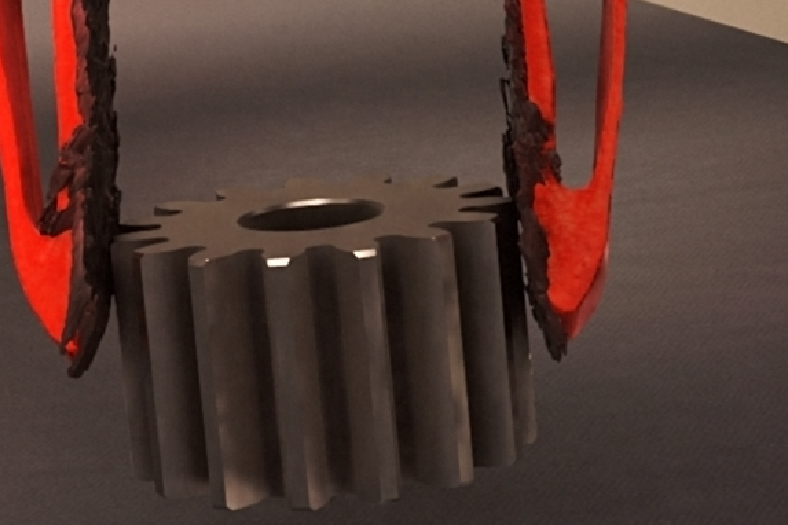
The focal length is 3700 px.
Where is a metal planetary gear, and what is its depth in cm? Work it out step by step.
Location: (354, 382)
Edges: (121, 363), (526, 322)
Size in the image = √((526 - 121)² + (363 - 322)²) = 407 px
Physical size ≈ 4.2 cm
Depth = focal length × physical size / size in the image = 3700 × 4.2 / 407 = 38.2 cm
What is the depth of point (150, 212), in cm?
76.8
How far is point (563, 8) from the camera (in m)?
0.978
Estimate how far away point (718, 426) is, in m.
0.577
